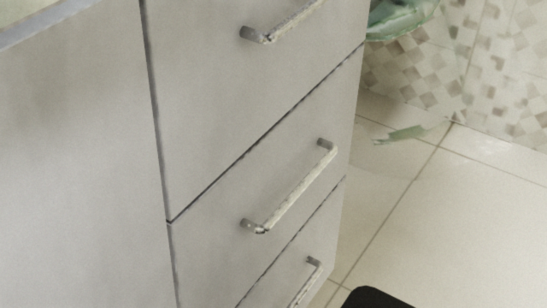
lens-to-point at x=61, y=125 distance (cm):
36
shallower of the point at x=415, y=90 and the point at x=48, y=79:
point at x=48, y=79
depth to the point at x=266, y=50 (cm):
55
true distance the point at x=61, y=125 to the point at x=433, y=30 (cm):
128
farther one between the point at x=222, y=95 and the point at x=433, y=30:
point at x=433, y=30
direct distance the point at x=307, y=139–the point at x=415, y=90 (cm):
98
the point at x=307, y=139 distance from viewpoint (cm):
71
